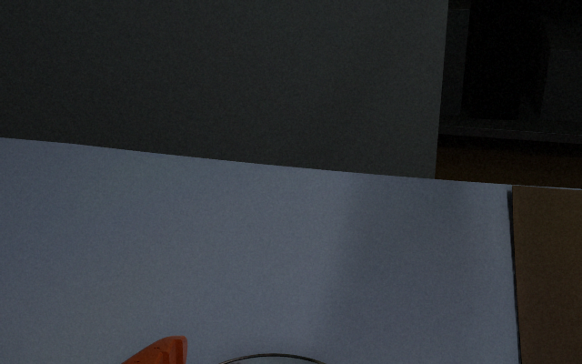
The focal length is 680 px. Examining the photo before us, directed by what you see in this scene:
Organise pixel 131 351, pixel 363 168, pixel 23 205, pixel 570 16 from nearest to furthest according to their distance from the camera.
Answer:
1. pixel 131 351
2. pixel 23 205
3. pixel 363 168
4. pixel 570 16

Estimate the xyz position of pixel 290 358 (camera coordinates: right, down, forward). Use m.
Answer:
(0.000, 0.059, 0.227)

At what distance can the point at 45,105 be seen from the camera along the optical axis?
883 millimetres

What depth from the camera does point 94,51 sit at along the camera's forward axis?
2.727ft

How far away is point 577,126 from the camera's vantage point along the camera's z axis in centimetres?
169.0

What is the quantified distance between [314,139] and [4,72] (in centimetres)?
40.4

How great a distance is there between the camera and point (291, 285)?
27.7 centimetres

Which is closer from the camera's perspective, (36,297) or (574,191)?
(36,297)

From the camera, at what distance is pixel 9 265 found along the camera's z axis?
0.297m

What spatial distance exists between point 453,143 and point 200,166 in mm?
1588

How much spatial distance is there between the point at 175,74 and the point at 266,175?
514mm

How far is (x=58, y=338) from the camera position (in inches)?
10.15

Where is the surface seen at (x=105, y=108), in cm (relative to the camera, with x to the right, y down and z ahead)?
(-23.8, -9.4, 87.3)

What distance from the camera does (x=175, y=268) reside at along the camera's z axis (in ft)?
0.951

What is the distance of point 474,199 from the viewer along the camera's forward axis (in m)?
0.324

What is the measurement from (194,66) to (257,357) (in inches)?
25.09

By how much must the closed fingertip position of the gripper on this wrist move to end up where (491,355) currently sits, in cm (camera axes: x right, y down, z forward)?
(8.8, 1.3, 3.8)

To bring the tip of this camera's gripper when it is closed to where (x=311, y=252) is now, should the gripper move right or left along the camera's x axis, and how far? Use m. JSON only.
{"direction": "right", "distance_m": 0.026}

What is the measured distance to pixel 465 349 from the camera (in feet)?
0.799

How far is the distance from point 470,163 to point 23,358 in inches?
64.21

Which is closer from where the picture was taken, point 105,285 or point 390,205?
point 105,285

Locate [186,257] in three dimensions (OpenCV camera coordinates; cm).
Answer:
(-4.5, 3.3, 29.6)

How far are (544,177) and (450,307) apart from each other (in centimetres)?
154.7

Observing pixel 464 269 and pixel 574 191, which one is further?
pixel 574 191

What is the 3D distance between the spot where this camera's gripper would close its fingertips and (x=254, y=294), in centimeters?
7.1

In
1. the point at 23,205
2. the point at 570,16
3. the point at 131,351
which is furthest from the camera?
the point at 570,16
